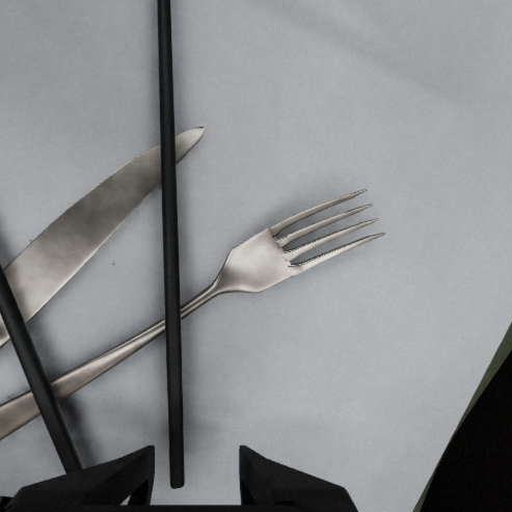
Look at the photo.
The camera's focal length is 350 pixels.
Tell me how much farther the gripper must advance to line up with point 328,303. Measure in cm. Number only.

1.3

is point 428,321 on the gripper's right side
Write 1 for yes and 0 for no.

1

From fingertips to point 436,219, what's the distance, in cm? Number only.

15.6

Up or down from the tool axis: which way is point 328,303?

up

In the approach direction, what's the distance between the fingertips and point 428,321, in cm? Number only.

2.7

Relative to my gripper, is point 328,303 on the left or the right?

right

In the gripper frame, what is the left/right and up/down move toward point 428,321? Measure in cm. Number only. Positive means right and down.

[11.8, -5.6]

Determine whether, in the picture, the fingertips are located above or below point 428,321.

below

